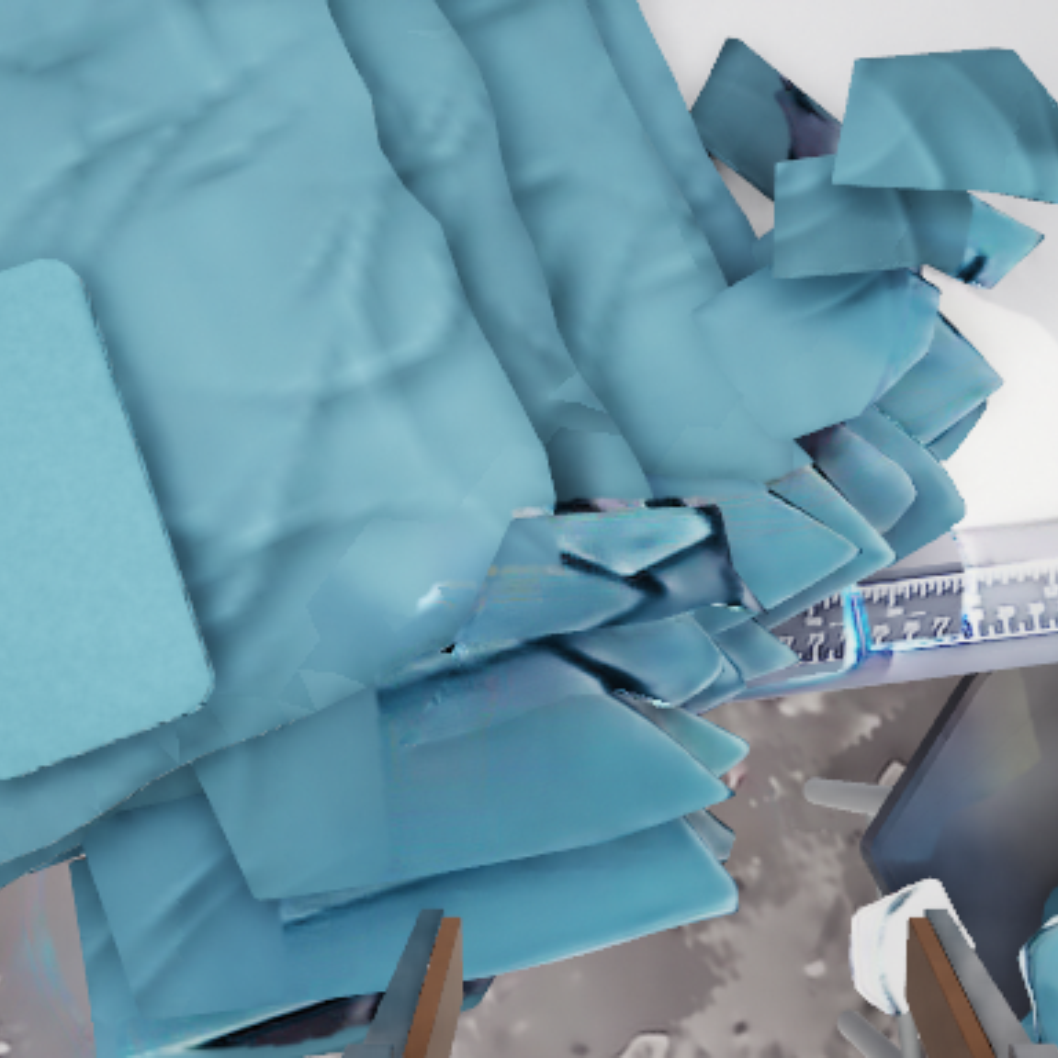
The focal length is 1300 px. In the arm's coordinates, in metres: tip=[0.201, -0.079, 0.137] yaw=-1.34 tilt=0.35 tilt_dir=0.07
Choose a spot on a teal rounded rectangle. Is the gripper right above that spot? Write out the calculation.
Teal rounded rectangle: pixel (59, 516)
Going straight down, the gripper lands at: (635, 882)
Offset right in the picture ~ -0.140 m
Offset up in the picture ~ 0.088 m
Picture right, in the arm's axes = (cos(yaw), sin(yaw)) = (cos(-1.34), sin(-1.34)) = (0.229, -0.973)
Picture up, in the arm's axes = (-sin(yaw), cos(yaw)) = (0.973, 0.229)
Move = offset right * picture right + offset up * picture up = -0.140 * (0.229, -0.973) + 0.088 * (0.973, 0.229) = (0.054, 0.156) m
Goal = tip + move = (0.201, -0.079) + (0.054, 0.156) = (0.255, 0.077) m
Distance to move = sqrt(0.054**2 + 0.156**2) = 0.165 m
Lined up (within 0.02 m)? 0.165 >= 0.02, so no
